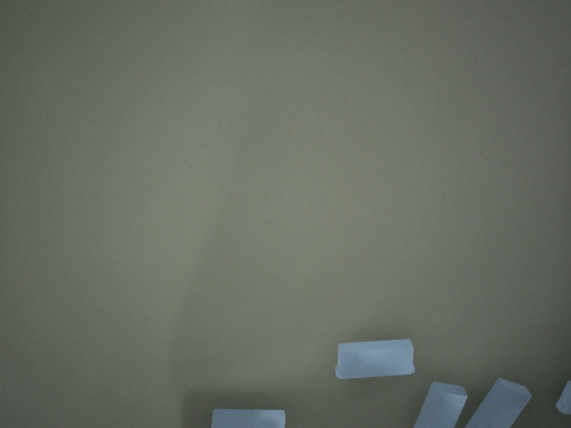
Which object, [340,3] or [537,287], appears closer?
[340,3]

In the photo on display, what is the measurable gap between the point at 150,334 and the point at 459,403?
59 millimetres

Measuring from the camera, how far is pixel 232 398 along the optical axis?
11.6 centimetres

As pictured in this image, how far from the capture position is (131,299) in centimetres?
10.6

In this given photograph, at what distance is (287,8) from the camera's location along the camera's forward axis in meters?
0.09

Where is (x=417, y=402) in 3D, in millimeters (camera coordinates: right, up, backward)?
(26, -37, -120)

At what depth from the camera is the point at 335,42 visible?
92 mm

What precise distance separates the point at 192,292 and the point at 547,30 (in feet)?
0.23

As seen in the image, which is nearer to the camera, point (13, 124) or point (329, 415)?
point (13, 124)

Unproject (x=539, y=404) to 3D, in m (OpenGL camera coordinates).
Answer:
(0.051, -0.038, -0.122)

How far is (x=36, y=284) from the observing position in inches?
4.10

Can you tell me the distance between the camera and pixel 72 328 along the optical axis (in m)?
0.11

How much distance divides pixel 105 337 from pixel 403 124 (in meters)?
0.06

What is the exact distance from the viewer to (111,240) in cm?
10.2

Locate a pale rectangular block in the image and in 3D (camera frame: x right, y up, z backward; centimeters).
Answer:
(349, 365), at (1.2, -2.7, -11.0)

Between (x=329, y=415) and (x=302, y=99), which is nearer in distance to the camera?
(x=302, y=99)

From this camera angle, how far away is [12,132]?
0.308 ft
